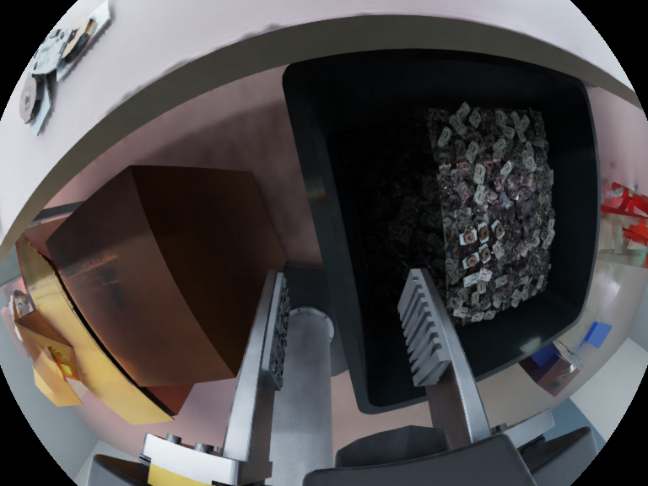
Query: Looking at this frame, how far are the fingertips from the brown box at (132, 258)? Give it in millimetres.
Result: 310 mm
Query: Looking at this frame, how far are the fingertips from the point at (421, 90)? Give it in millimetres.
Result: 292 mm
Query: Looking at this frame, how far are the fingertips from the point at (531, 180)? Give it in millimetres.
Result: 397 mm
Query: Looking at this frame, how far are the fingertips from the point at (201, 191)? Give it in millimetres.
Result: 395 mm
